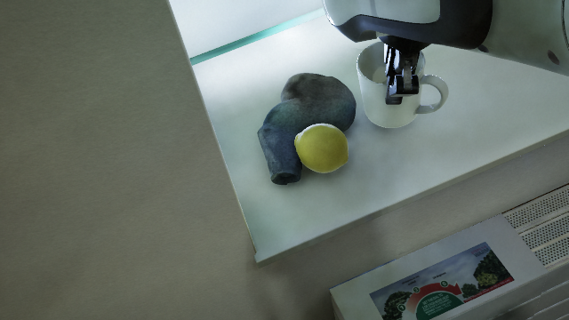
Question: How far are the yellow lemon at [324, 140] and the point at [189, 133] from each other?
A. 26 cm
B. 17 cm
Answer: A. 26 cm

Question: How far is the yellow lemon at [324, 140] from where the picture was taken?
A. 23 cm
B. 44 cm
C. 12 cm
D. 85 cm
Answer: D. 85 cm

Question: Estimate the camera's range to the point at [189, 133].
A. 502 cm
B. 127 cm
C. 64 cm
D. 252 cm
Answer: C. 64 cm

